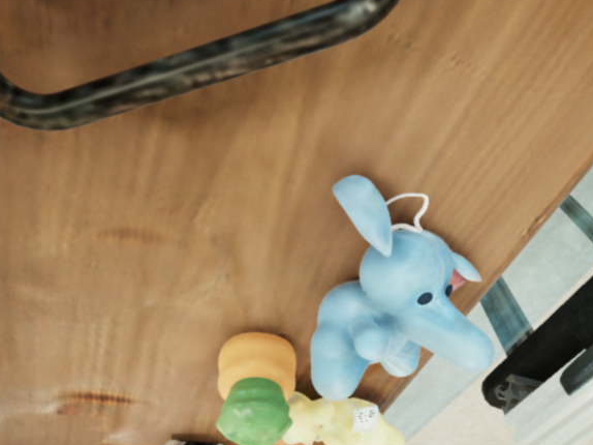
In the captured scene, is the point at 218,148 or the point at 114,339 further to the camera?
the point at 114,339

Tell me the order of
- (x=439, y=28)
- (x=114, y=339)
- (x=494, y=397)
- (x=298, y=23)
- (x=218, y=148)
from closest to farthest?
(x=298, y=23), (x=439, y=28), (x=218, y=148), (x=114, y=339), (x=494, y=397)

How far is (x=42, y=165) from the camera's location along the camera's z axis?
5.73 inches

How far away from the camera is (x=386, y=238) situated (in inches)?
5.34

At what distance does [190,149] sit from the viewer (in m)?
0.14

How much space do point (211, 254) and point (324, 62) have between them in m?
0.08

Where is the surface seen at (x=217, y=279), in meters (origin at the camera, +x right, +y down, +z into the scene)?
(-0.033, 0.024, 0.175)

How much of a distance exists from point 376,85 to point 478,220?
6.8cm

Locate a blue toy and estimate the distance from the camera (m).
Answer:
(384,298), 0.142 m

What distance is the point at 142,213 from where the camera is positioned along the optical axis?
15.7 centimetres

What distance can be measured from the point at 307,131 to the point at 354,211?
3.1 cm

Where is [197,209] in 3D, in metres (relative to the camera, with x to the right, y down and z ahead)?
(-0.036, -0.005, 0.156)

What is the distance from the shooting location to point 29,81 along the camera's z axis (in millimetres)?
130

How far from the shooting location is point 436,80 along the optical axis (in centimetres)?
13.0

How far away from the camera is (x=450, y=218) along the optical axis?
15.9 cm

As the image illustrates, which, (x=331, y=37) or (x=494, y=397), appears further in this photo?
(x=494, y=397)

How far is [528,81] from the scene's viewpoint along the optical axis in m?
0.13

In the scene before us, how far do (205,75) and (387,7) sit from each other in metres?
0.04
